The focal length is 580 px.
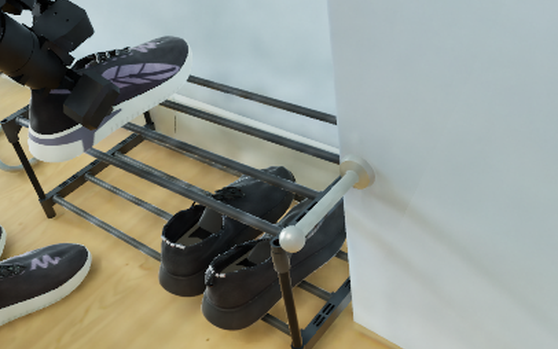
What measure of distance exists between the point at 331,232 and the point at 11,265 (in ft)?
1.602

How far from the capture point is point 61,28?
0.671 meters

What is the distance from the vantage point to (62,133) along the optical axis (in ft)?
2.444

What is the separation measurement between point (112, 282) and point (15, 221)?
0.277m

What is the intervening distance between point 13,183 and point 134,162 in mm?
270

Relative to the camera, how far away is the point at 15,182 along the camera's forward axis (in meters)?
1.145

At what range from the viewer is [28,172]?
97.8 centimetres

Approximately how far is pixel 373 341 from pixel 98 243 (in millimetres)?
488

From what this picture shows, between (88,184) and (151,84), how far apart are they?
380 millimetres

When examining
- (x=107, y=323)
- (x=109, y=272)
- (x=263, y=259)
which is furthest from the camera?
(x=109, y=272)

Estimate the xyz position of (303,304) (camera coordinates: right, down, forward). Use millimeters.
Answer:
(34, 185, 829)

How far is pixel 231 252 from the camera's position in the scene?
0.776 meters

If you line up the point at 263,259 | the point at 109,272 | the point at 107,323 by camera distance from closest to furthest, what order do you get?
the point at 263,259 < the point at 107,323 < the point at 109,272

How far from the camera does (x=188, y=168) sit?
43.80 inches

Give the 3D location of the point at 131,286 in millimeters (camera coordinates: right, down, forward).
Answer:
(-230, 174, 892)

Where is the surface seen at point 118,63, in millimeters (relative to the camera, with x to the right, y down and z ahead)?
(-221, -152, 799)

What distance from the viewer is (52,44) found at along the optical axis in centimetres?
65.8

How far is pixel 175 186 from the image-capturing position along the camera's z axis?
0.727 metres

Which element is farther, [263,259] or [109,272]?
[109,272]

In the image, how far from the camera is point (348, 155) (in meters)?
0.607

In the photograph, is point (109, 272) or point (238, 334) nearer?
point (238, 334)

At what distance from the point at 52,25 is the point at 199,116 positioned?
10.07 inches
